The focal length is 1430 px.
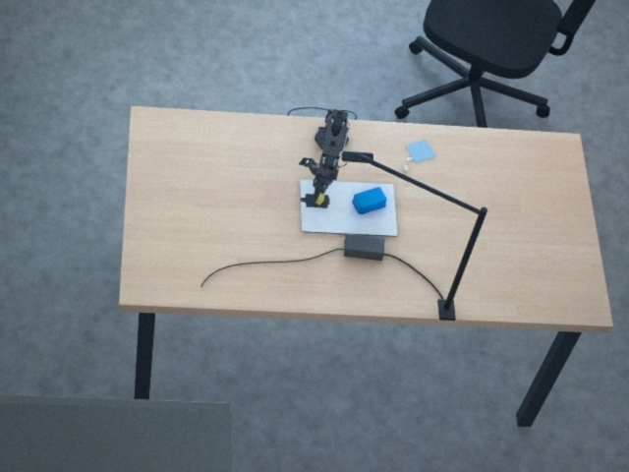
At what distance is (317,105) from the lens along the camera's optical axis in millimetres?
5717

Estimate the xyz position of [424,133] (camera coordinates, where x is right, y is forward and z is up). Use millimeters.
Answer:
(361, 4716, 339)

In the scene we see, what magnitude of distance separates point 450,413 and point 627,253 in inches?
41.13

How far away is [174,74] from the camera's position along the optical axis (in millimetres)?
5714

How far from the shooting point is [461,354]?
5129 mm

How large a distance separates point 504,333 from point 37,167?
6.040 feet

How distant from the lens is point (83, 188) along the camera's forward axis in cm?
533.4

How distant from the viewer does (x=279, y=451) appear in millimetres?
4813

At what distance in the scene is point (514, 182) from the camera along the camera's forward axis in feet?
15.241

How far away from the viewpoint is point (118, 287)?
16.744 ft

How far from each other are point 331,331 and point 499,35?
130.1 cm

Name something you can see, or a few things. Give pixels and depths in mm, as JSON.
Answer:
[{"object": "blue rectangular bin", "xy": [374, 199], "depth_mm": 4479}, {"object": "blue square sheet", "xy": [425, 151], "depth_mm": 4668}, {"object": "dark grey ridged box", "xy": [375, 246], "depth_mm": 4373}]

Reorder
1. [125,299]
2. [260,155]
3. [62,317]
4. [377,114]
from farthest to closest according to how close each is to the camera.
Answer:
[377,114] > [62,317] > [260,155] > [125,299]

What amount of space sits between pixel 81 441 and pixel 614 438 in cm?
271.9

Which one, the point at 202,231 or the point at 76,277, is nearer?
the point at 202,231

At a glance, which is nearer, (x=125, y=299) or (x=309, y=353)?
(x=125, y=299)

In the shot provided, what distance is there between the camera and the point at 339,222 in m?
4.452

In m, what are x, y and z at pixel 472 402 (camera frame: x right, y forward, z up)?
(0.554, 5.020, -0.585)
